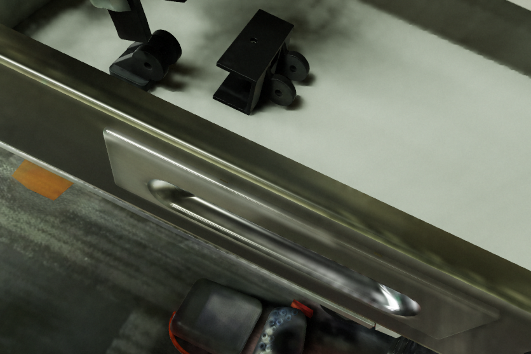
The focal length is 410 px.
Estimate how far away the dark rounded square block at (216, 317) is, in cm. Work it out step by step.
Real size ≈ 16.7 cm
Opposite edges: (182, 300), (250, 334)
Size in the image = √((250 − 182)² + (334 − 300)²) = 76 px
Depth = focal length × real size ÷ size in the image = 410 × 16.7 ÷ 76 = 90.1 cm
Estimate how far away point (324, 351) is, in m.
0.992
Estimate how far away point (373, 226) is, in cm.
18.1
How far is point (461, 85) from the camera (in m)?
0.382
